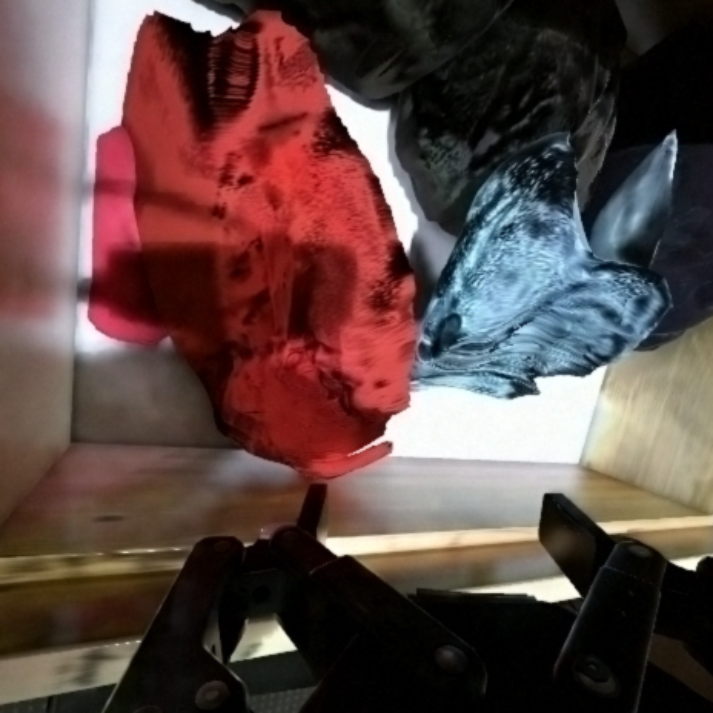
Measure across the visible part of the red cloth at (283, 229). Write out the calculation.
True size ≈ 15.8 cm
Endpoints: (149, 277), (384, 194)
Size in pixels = sqrt((384 - 149)^2 + (277 - 194)^2) = 249 px
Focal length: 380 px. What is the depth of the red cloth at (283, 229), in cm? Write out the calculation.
Distance from the camera = focal length * true size / size in pixels = 380 * 15.8 / 249 = 24.1 cm
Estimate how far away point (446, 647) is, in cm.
6.8
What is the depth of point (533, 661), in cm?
7.3
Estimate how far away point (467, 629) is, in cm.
8.1
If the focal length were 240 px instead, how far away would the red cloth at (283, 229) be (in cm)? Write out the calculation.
Distance from the camera = focal length * true size / size in pixels = 240 * 15.8 / 249 = 15.2 cm
